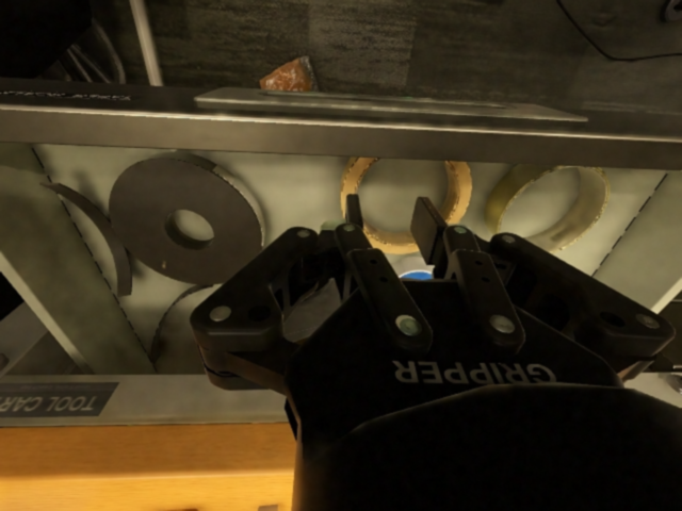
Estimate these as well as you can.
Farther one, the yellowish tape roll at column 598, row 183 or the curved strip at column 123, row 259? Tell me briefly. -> The curved strip, by depth.
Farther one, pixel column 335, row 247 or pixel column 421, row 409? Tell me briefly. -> Pixel column 335, row 247, by depth.
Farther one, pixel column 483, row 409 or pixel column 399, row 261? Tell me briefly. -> Pixel column 399, row 261, by depth.
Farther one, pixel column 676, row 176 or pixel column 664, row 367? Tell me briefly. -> Pixel column 664, row 367, by depth.
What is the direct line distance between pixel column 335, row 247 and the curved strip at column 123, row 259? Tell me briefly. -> Approximately 23.9cm.
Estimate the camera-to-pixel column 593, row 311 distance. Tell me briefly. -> Depth: 8.4cm.
